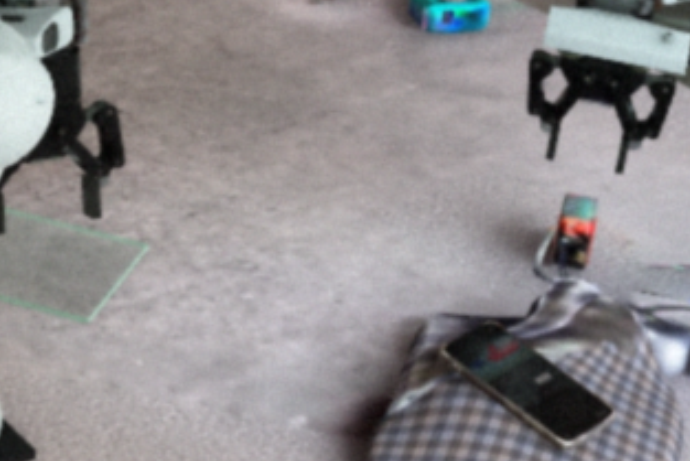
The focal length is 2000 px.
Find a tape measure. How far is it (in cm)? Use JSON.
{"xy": [572, 223], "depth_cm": 196.6}
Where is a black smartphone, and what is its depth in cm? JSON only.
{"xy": [523, 395], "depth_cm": 167.1}
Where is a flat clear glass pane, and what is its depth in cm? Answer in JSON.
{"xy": [56, 276], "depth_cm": 185.3}
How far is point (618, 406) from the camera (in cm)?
171.5
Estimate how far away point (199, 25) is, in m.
2.405
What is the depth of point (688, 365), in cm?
187.5
